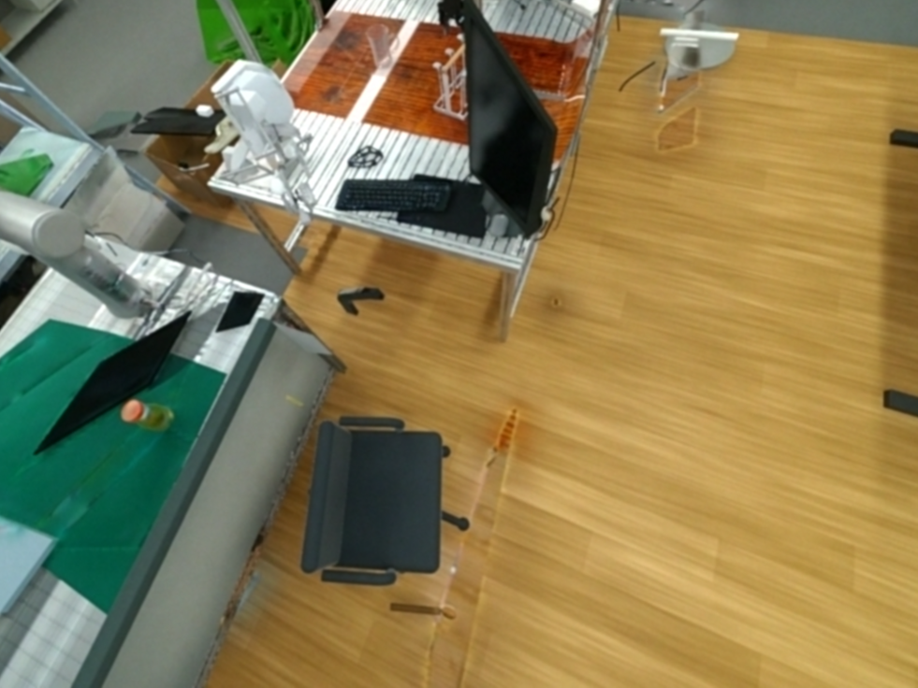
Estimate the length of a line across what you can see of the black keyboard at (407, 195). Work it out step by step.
True size ≈ 38.3 cm
Edge pixels: (338, 195), (449, 196)
Size in pixels = √((449 − 338)² + (196 − 195)²) = 111 px
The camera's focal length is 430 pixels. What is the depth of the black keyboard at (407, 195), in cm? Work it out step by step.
Distance from the camera = focal length × true size / size in pixels = 430 × 38.3 / 111 = 148.4 cm
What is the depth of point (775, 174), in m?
2.166
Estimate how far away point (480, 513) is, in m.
1.724
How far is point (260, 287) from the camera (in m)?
2.311
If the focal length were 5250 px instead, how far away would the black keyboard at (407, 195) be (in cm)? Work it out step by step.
Distance from the camera = focal length × true size / size in pixels = 5250 × 38.3 / 111 = 1811.5 cm
